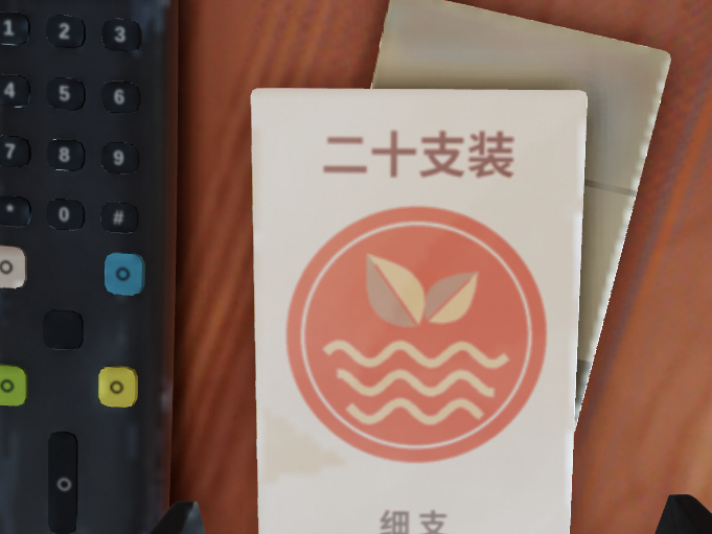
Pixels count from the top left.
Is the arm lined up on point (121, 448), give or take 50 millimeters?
no

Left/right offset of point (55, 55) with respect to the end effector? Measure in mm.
70 millimeters to the left

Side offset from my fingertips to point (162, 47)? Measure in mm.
50 millimeters to the left

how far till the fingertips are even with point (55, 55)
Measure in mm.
71 millimeters

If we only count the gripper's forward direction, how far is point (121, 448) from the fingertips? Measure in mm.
32 millimeters

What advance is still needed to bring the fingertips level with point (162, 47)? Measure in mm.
75 millimeters

